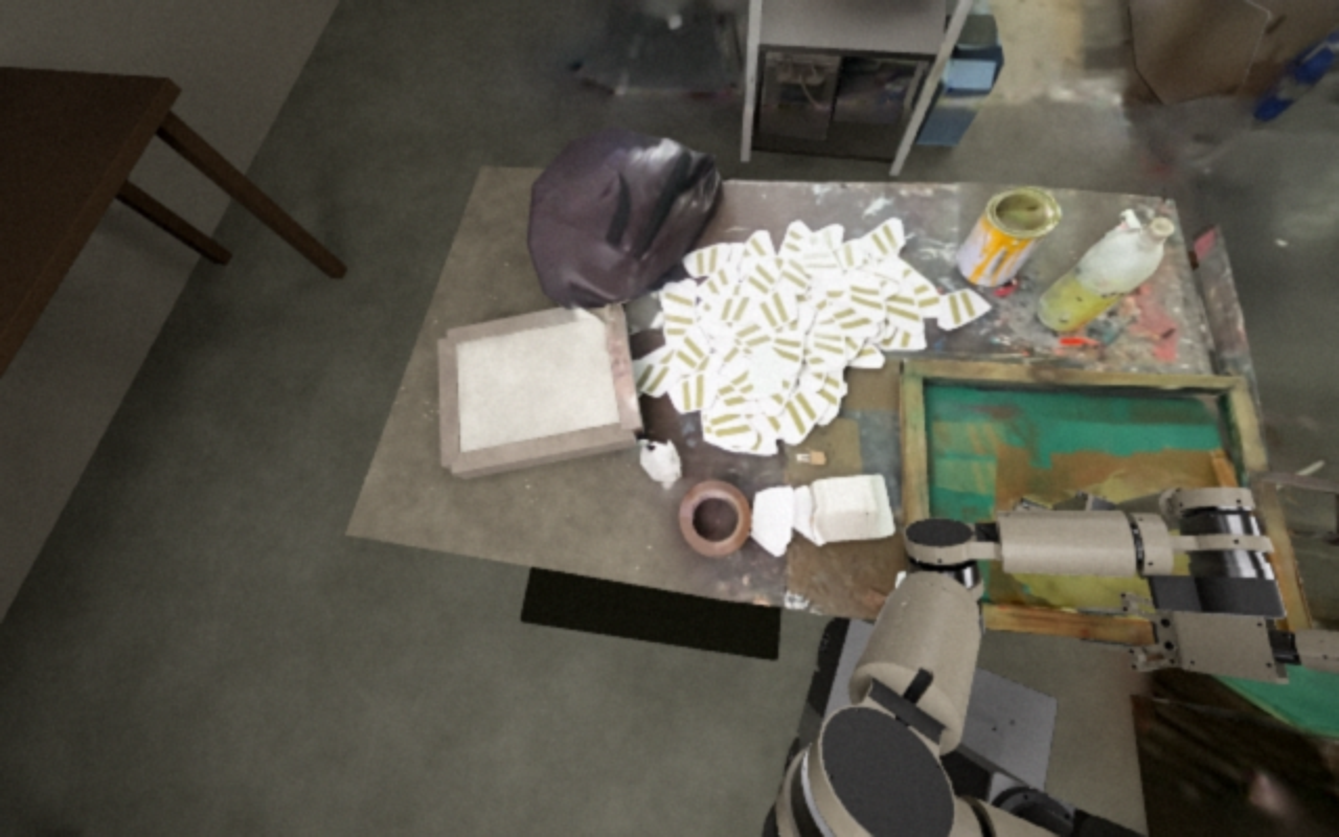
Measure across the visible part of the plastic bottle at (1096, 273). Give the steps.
Real size ≈ 9.2 cm
Opposite edges: (1083, 257), (1118, 301)
Size in the image = √((1118 − 1083)² + (301 − 257)²) = 56 px
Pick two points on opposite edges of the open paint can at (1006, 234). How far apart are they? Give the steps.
Real size ≈ 11.1 cm
Opposite edges: (981, 213), (1029, 255)
Size in the image = √((1029 − 981)² + (255 − 213)²) = 64 px
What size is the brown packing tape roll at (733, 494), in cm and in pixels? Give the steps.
Real size ≈ 12.2 cm
Opposite edges: (714, 479), (714, 556)
Size in the image = 556 − 479 = 77 px
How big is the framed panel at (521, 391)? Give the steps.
Real size ≈ 36.0 cm
Opposite edges: (439, 407), (633, 370)
Size in the image = √((633 − 439)² + (407 − 370)²) = 197 px
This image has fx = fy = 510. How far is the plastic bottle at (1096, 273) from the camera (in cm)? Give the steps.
Depth = focal length × real size / size in the image = 510 × 9.2 / 56 = 83.8 cm
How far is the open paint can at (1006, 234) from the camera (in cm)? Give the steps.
Depth = focal length × real size / size in the image = 510 × 11.1 / 64 = 88.5 cm
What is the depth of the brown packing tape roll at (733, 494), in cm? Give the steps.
Depth = focal length × real size / size in the image = 510 × 12.2 / 77 = 80.8 cm
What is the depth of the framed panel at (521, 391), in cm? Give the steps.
Depth = focal length × real size / size in the image = 510 × 36.0 / 197 = 93.2 cm
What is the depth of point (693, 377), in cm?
96.1
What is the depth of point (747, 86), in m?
1.845
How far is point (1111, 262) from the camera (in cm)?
78.3
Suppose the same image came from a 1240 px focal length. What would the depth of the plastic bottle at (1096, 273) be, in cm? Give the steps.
Depth = focal length × real size / size in the image = 1240 × 9.2 / 56 = 203.7 cm
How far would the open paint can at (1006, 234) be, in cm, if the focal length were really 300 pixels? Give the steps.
Depth = focal length × real size / size in the image = 300 × 11.1 / 64 = 52.0 cm
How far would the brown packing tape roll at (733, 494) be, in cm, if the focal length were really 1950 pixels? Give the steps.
Depth = focal length × real size / size in the image = 1950 × 12.2 / 77 = 309.0 cm
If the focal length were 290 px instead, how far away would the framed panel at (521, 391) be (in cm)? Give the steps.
Depth = focal length × real size / size in the image = 290 × 36.0 / 197 = 53.0 cm
